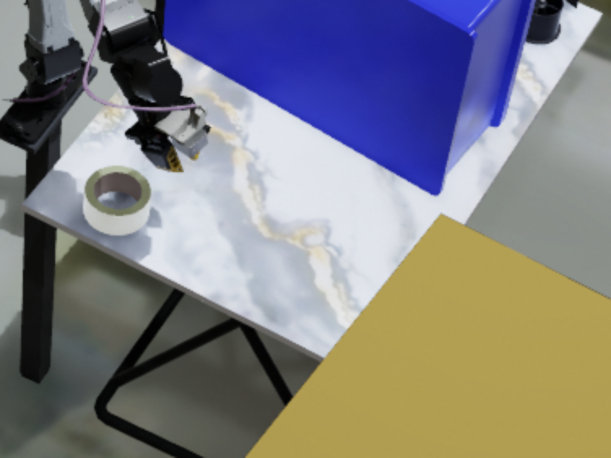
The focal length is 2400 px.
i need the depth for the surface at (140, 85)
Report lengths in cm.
354
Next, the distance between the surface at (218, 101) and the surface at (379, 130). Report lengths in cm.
29
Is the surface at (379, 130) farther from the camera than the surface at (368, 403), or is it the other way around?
surface at (379, 130)
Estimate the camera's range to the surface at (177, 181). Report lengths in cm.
388
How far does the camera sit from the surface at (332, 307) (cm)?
375
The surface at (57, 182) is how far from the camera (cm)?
385
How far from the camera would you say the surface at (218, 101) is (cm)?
400
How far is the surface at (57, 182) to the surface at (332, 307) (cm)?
49
